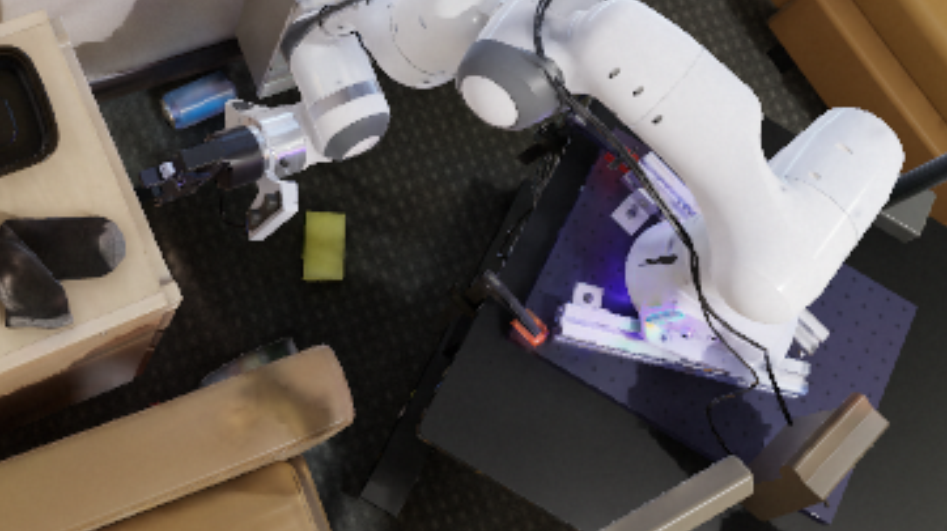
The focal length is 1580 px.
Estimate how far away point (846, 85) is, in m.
2.75
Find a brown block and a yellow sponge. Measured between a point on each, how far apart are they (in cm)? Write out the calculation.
Brown block: at (825, 453), depth ≈ 169.6 cm
Yellow sponge: at (325, 236), depth ≈ 266.5 cm
Difference in the image plane ≈ 59.8 cm
Depth difference = 266.5 - 169.6 = 96.9 cm
Total distance = √(difference in the image plane² + depth difference²) = √(59.8² + 96.9²) = 113.9 cm
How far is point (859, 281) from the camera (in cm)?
203.2
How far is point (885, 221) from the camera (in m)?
2.06
